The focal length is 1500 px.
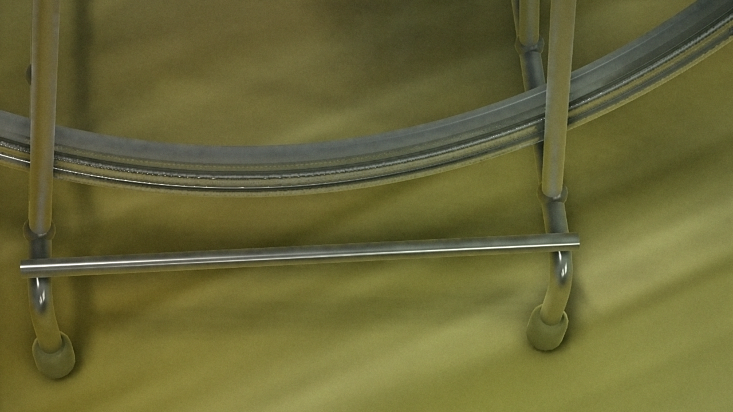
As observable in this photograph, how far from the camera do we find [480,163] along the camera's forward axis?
360mm

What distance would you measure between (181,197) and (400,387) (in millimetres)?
69

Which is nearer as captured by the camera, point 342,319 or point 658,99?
point 342,319

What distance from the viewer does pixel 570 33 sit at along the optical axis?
26.7cm

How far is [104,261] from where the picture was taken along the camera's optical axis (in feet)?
1.00

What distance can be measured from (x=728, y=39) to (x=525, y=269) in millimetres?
76

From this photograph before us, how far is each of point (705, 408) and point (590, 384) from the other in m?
0.03

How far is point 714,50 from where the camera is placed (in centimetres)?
30.1

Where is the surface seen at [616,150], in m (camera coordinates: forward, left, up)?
(0.364, -0.061, 0.013)

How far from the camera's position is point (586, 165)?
0.36m

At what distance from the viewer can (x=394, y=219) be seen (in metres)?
0.35

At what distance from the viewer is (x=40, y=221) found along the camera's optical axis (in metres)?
0.30

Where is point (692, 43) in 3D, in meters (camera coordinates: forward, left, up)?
(0.299, -0.065, 0.032)

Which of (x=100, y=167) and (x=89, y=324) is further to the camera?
(x=89, y=324)

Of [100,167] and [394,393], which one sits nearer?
[100,167]

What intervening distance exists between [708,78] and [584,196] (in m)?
0.05

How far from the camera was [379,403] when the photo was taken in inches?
12.93
